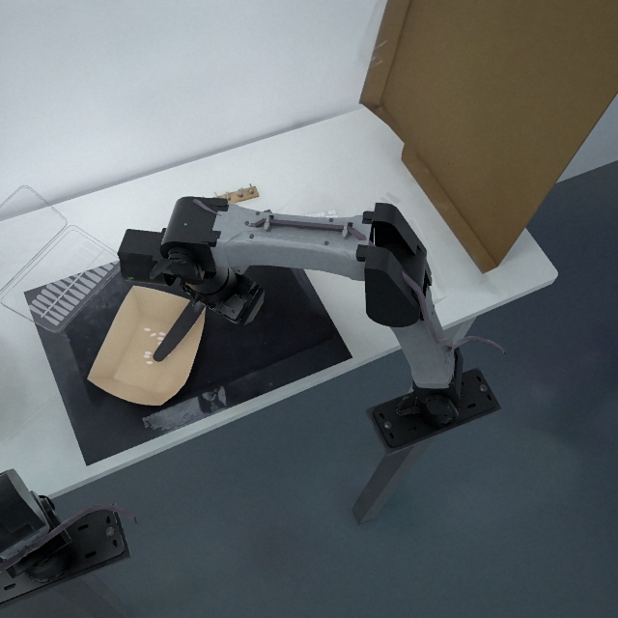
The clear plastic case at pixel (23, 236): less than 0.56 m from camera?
No.
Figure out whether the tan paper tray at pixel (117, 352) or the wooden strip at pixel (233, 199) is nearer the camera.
The tan paper tray.
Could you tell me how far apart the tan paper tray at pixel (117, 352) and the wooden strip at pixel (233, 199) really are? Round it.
Roughly 0.4 m.
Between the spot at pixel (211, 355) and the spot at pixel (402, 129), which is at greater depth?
The spot at pixel (402, 129).
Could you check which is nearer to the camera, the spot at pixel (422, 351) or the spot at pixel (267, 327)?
The spot at pixel (422, 351).
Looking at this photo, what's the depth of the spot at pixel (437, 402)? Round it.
Roughly 1.0 m.
